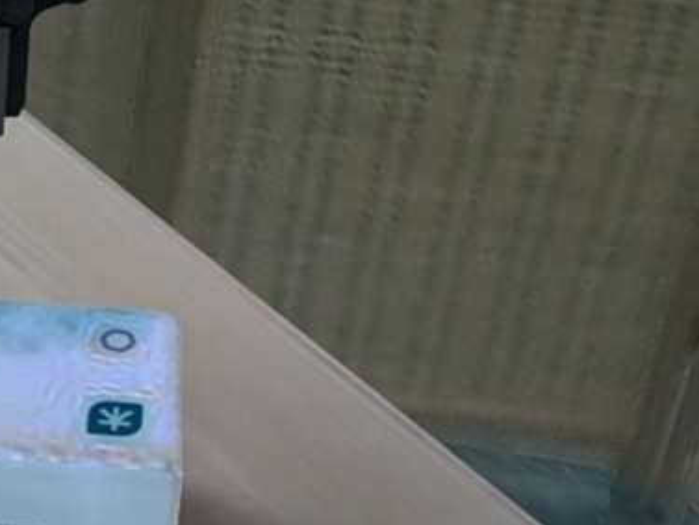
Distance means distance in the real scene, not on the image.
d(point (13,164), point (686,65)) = 86 cm
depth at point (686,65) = 180 cm
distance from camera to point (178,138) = 190 cm
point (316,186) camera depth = 191 cm
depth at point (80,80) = 181 cm
